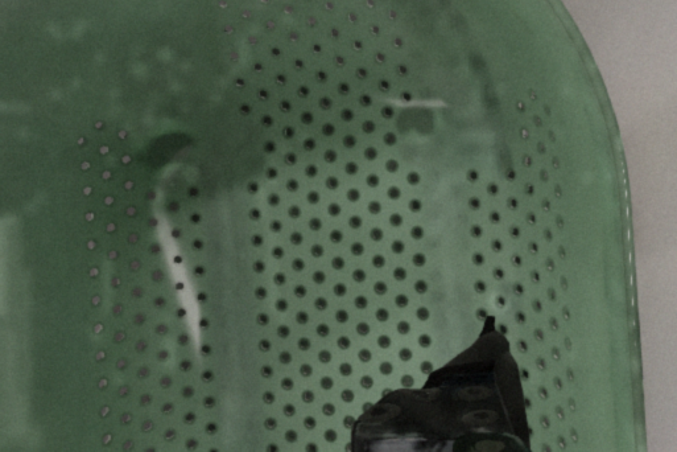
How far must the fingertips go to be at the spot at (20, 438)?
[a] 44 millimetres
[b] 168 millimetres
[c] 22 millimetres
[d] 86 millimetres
b

